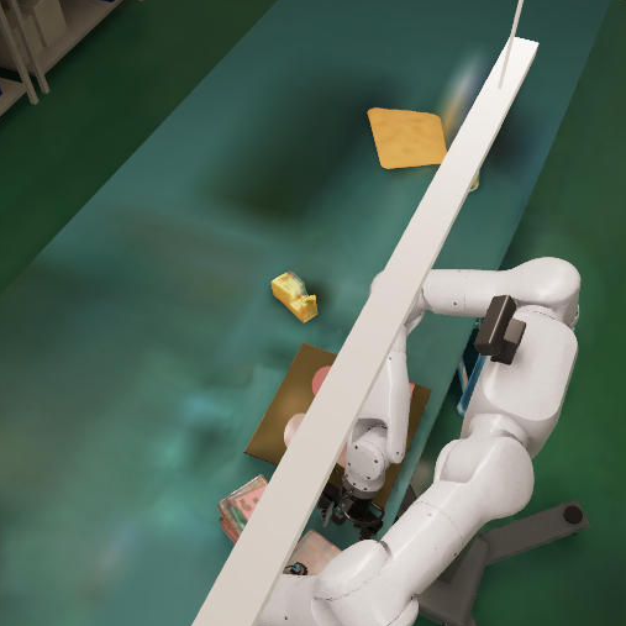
The distance from the spot at 469,594 to the cardboard sheet at 293,389 is 88 cm.
The orange cloth at 414,133 appears at a camera distance of 230 cm.
The straight-line distance between the yellow tape dispenser at 293,288 and the orange cloth at 414,133 is 80 cm.
Seen from the camera, the yellow tape dispenser at 293,288 lies at a depth of 186 cm.
Relative to the camera, the spot at 220,287 sits at a depth of 196 cm.
